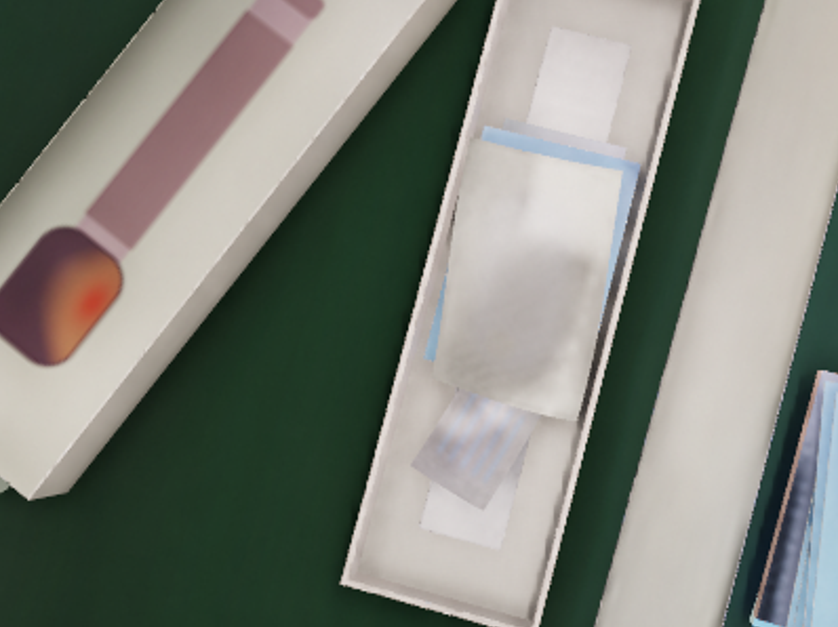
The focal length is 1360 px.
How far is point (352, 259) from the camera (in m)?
0.504
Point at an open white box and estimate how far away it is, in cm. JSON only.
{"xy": [571, 28], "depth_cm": 49.2}
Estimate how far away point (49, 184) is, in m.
0.476
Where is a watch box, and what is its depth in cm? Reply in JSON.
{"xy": [316, 59], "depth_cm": 47.3}
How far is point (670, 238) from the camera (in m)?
0.497
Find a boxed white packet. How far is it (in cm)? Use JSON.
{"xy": [540, 289], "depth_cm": 46.9}
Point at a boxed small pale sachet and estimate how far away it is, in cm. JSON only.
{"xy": [491, 430], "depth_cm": 47.4}
